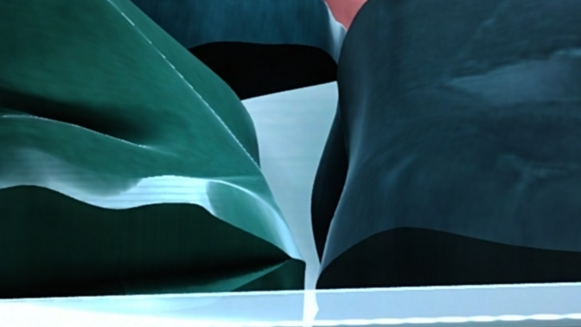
Prompt: Are the camera and the spot at x=511, y=92 separated by more than 6 inches?
Response: yes

Prompt: How far is the spot at x=111, y=130 from me, looking through this camera?
Response: approx. 14.9 inches

Prompt: Compute the depth of the spot at x=122, y=60 in camera coordinates.
Response: approx. 15.2 inches

